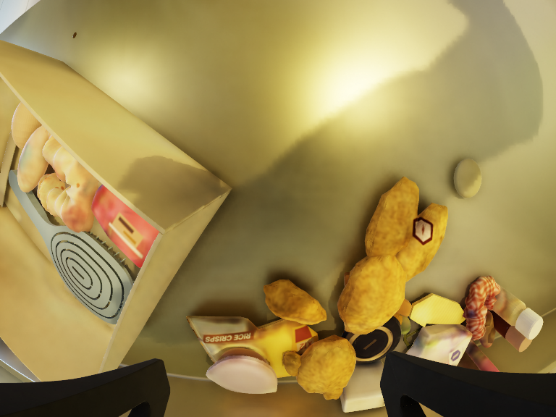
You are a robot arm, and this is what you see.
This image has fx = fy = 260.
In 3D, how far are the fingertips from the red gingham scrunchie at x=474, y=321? It's 29.7cm.
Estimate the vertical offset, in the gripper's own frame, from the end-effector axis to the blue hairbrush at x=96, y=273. Go 1.5cm down.
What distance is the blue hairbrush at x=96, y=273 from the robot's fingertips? My estimate: 20.9cm.
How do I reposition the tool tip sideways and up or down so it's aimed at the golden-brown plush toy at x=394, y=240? Translate 9.9cm right and 1.7cm up.
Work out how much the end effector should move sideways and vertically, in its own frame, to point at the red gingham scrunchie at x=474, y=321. Go 23.6cm right and 9.2cm down.
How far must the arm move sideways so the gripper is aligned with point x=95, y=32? Around 21.4cm left.
